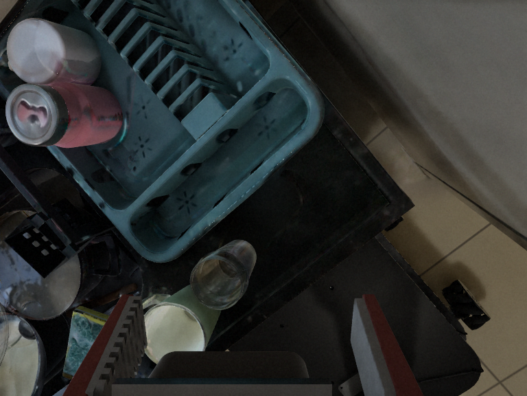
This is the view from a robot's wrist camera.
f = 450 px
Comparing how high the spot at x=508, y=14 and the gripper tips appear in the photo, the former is higher.
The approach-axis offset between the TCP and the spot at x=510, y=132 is 127 mm.
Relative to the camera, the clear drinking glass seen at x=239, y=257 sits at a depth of 575 mm.
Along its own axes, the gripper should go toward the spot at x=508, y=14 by 90 mm to the right and 95 mm up.
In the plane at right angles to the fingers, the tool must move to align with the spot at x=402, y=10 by 91 mm to the right and 95 mm up.
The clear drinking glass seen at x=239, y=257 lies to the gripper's left.
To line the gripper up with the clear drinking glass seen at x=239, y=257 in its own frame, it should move 25 mm to the left and 198 mm down.
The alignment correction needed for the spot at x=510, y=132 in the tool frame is 146 mm to the right and 31 mm up.
